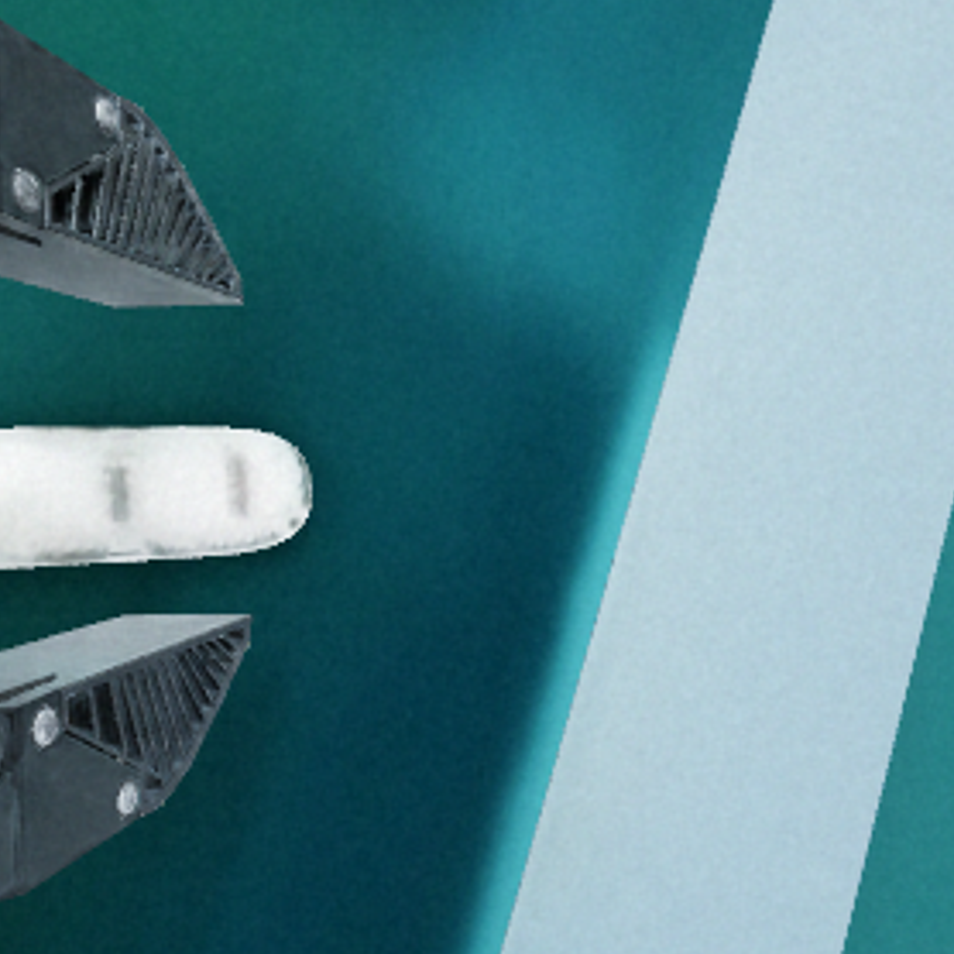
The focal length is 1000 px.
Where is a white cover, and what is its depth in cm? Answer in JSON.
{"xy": [176, 502], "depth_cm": 24.7}
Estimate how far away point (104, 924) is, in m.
0.249
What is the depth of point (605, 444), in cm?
30.9
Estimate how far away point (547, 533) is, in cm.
30.1
